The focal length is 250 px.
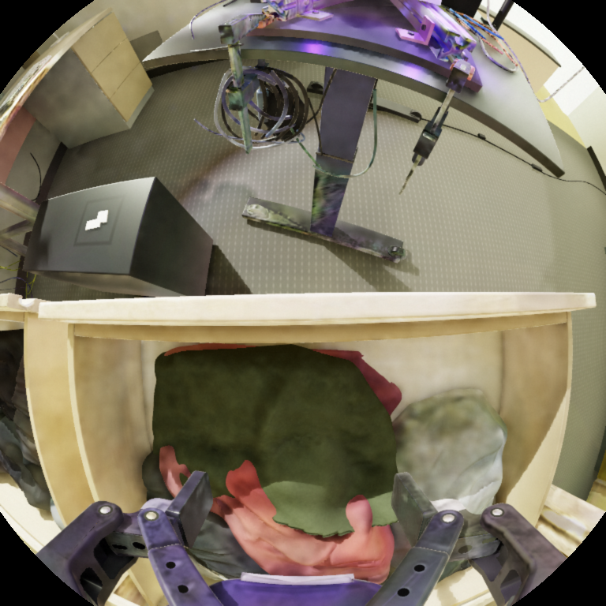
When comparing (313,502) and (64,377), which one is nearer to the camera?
(313,502)

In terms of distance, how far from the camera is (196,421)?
22.0 cm

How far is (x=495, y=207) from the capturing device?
0.96 metres

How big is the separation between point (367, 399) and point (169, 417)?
227 millimetres

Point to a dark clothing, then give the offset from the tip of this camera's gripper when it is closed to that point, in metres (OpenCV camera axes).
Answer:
(283, 422), offset (-0.015, 0.009, 0.089)

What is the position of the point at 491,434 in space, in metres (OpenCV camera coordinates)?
(0.240, 0.167, 0.228)

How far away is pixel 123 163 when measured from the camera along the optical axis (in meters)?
0.99

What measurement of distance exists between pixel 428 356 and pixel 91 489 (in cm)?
47.2

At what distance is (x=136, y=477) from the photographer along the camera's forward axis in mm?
245

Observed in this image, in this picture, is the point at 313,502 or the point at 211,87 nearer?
the point at 313,502

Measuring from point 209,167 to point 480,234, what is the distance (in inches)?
49.87

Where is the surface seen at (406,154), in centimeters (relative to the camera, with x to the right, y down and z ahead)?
(49.0, -70.3, 98.6)

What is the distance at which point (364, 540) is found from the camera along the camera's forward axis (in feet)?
0.53

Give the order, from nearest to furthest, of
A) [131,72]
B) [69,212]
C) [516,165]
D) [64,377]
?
[64,377], [69,212], [131,72], [516,165]

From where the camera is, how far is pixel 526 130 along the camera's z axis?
175 mm

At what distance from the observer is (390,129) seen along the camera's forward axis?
100.6 cm

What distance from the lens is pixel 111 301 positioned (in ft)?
0.50

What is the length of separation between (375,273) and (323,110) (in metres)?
0.65
